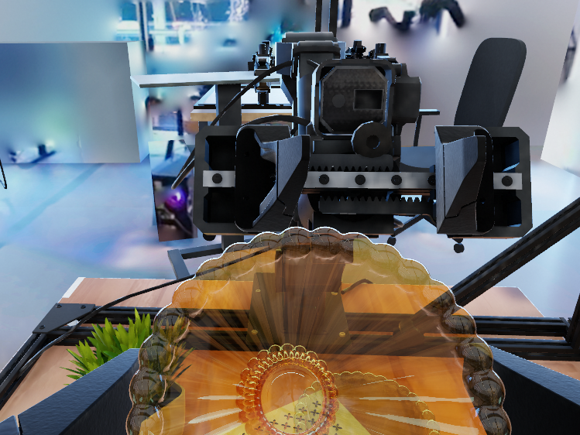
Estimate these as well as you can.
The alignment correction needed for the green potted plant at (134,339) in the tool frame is 124 millimeters left and 152 millimeters down.
